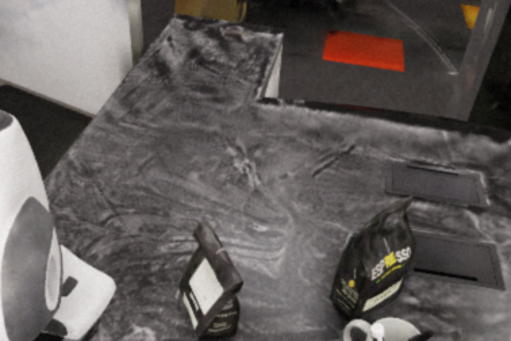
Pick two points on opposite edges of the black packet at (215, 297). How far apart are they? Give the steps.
Physical span ≈ 15.4 cm
Endpoints: (196, 248), (230, 336)
Apparent span = √((230 - 196)² + (336 - 248)²) = 94 px
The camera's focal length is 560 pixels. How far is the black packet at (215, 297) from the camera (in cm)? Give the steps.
Depth = focal length × physical span / apparent span = 560 × 15.4 / 94 = 91.7 cm
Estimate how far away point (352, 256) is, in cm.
88.4
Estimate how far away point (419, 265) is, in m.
1.08
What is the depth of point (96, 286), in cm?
49.2
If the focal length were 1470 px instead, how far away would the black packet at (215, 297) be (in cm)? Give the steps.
Depth = focal length × physical span / apparent span = 1470 × 15.4 / 94 = 240.8 cm
